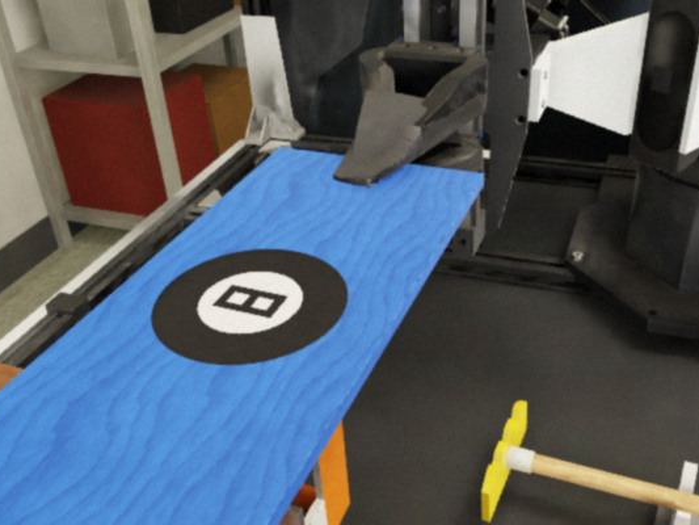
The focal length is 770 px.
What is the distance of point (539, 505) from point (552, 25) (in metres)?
0.243

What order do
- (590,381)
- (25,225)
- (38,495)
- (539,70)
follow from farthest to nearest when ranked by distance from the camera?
1. (25,225)
2. (590,381)
3. (539,70)
4. (38,495)

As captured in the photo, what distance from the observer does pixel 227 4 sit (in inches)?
81.71

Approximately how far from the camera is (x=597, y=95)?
365 millimetres

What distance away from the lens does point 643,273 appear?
1.716 ft

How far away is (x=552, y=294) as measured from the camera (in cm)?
55.0

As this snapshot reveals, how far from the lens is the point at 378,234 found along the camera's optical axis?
0.248m

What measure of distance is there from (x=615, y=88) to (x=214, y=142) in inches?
75.26

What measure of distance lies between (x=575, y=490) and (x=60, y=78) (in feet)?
6.478

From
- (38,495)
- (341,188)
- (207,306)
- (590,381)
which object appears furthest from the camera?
(590,381)

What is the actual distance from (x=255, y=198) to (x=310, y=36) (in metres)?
0.501

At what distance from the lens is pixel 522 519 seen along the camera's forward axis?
390mm

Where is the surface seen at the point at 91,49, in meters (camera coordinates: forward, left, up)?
(1.801, 0.597, 0.493)

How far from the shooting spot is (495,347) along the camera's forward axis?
50.6 centimetres

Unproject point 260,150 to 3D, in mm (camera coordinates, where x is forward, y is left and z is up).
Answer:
(754, 87, 109)

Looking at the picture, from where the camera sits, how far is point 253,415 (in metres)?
0.183

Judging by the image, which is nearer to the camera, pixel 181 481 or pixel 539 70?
pixel 181 481

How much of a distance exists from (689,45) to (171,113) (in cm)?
171.9

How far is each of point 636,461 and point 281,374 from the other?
29.2 centimetres

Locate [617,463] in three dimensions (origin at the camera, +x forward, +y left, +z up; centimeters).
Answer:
(41.6, -14.5, -10.9)

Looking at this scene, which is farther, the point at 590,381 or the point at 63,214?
the point at 63,214

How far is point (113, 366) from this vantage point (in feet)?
0.661
